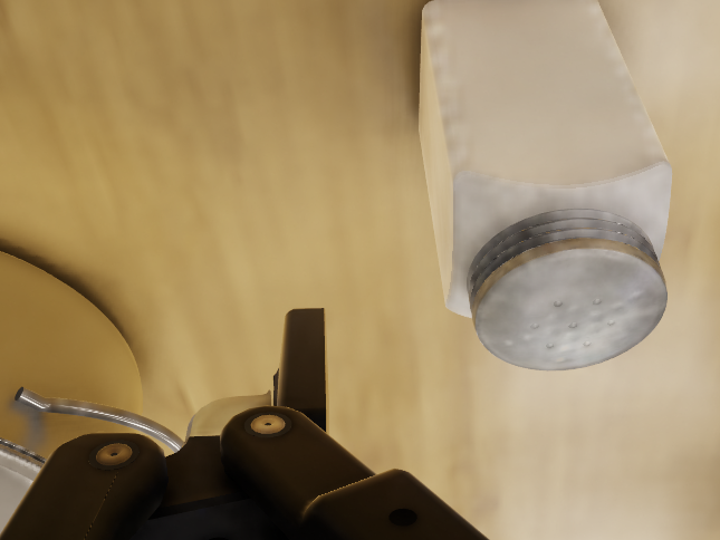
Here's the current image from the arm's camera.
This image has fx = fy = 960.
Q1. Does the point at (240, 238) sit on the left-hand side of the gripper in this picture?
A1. yes

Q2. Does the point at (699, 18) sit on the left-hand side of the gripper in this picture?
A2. no

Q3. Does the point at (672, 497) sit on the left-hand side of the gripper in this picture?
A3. no

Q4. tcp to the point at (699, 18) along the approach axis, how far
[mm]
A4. 40

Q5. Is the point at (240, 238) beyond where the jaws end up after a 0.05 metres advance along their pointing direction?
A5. yes

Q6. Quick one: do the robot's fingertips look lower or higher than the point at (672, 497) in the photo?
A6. higher

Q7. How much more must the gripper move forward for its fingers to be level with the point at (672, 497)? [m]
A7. 0.12

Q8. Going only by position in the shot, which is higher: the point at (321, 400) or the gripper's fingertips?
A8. the gripper's fingertips

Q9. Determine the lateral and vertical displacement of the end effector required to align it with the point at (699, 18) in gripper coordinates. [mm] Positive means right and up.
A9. (40, 51)

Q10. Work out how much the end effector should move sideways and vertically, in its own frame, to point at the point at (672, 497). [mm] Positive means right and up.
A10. (82, -116)

